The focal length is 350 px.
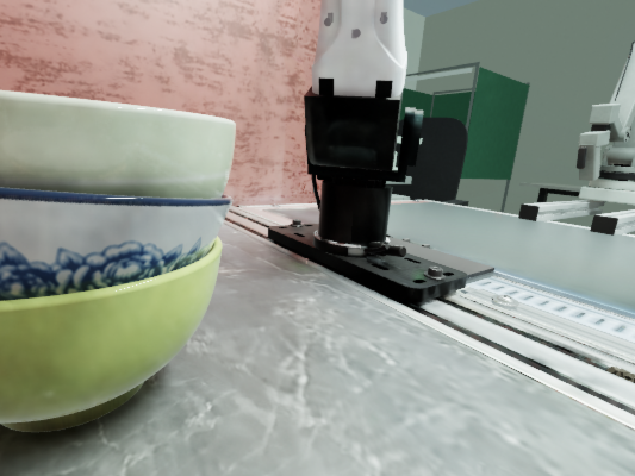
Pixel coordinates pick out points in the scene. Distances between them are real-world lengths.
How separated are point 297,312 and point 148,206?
0.14 metres

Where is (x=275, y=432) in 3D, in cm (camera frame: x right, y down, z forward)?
(-1.5, 6.8, 12.2)

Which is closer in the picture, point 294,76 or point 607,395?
point 607,395

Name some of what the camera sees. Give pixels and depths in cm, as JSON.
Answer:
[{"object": "yellow green bowl", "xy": [125, 331], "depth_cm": 9.1}]

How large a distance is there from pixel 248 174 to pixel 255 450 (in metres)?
0.52

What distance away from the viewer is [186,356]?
16.0 cm

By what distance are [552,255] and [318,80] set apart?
1.070 ft

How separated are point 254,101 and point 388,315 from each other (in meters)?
0.47

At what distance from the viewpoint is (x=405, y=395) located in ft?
0.48

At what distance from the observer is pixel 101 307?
84 mm

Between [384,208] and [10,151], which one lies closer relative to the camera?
[10,151]

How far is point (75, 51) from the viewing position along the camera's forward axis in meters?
0.41

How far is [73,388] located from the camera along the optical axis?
0.09 m

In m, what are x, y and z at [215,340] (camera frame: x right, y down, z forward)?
(-0.052, 0.052, 0.175)

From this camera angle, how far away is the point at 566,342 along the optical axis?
0.671 feet

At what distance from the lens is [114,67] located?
439mm

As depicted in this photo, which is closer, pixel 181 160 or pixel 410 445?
pixel 181 160

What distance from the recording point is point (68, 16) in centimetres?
40.0
